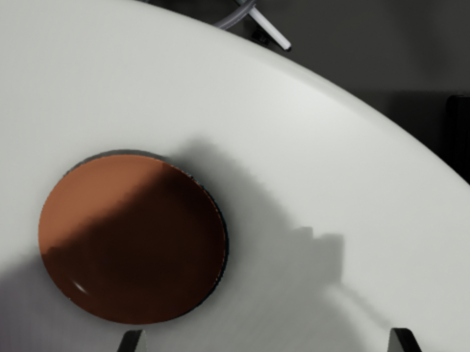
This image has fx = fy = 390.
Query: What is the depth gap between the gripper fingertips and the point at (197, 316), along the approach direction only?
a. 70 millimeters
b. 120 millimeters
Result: a
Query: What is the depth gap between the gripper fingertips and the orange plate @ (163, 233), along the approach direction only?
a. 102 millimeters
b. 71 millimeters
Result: b
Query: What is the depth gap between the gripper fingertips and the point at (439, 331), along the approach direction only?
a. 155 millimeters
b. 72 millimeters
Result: b
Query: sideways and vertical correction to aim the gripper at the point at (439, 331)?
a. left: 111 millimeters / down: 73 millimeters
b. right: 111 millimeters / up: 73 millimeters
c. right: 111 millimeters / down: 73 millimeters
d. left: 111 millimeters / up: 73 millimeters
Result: c
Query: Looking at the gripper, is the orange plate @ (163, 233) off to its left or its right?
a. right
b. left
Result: b
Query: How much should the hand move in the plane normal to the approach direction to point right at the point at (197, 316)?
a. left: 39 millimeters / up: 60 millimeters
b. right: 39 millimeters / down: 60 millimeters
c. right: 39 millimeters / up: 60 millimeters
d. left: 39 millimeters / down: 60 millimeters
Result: d
